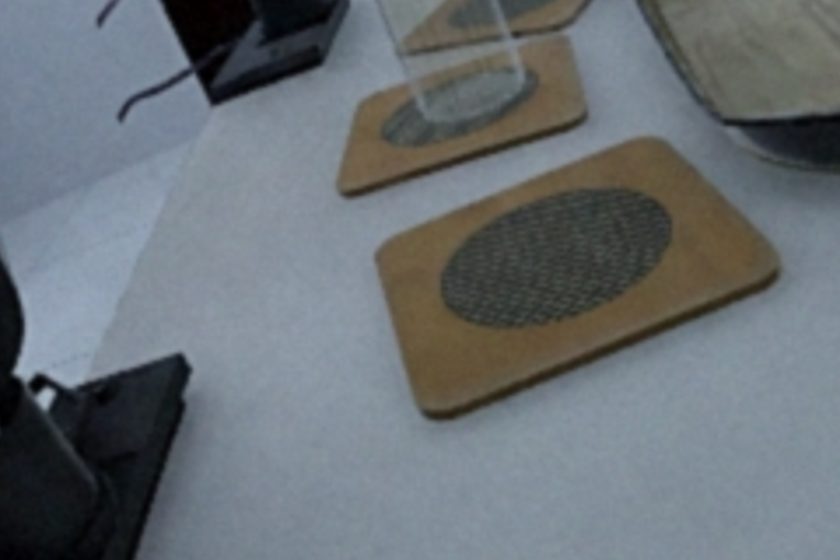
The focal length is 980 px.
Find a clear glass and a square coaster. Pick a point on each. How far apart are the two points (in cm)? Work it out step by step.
Clear glass: pixel (435, 22), depth ≈ 51.5 cm
Square coaster: pixel (551, 292), depth ≈ 38.8 cm
Offset in the image plane ≈ 16.9 cm
Depth offset = 51.5 − 38.8 = 12.7 cm
Total distance = √(offset in the image plane² + depth offset²) = √(16.9² + 12.7²) = 21.1 cm
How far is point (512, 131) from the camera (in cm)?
52.4
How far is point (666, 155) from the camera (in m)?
0.450
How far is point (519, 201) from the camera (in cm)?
45.7
